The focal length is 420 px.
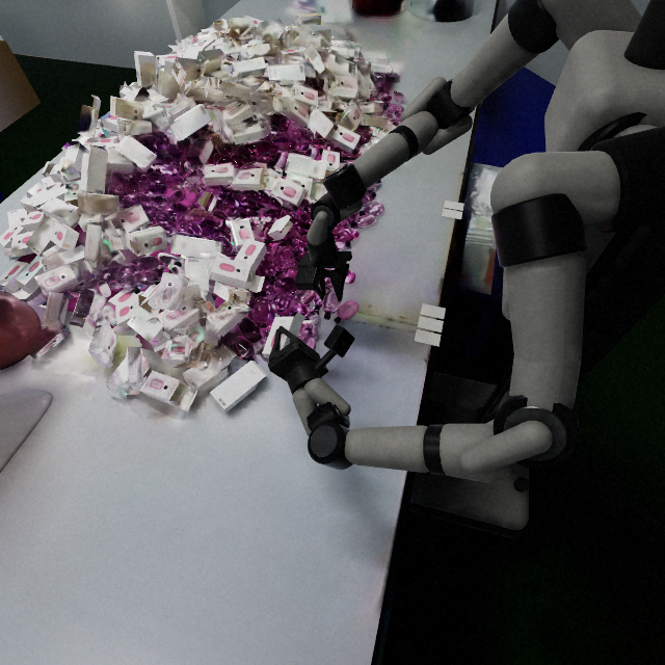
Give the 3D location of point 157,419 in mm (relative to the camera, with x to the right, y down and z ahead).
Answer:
(-356, 176, 846)

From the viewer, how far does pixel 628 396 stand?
166.7 centimetres

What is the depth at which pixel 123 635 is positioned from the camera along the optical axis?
0.640 metres

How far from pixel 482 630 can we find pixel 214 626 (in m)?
0.962

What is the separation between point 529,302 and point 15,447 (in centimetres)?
94.0

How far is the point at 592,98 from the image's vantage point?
45.4 cm

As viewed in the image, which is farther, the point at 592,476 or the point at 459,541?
the point at 592,476

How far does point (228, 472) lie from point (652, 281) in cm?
79.0

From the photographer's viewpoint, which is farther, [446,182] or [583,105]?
[446,182]

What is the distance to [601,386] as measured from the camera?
169.6 cm

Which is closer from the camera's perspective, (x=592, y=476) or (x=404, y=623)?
(x=404, y=623)

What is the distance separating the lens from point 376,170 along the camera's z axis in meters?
0.754

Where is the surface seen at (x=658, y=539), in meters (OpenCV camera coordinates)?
(1.069, 0.680, 1.367)

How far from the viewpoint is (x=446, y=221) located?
46.53 inches

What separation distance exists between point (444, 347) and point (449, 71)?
115.2 centimetres

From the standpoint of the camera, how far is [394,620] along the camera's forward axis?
1252 mm

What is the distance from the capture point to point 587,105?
459mm

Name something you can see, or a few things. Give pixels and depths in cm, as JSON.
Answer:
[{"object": "white box", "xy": [244, 387], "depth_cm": 85.2}]
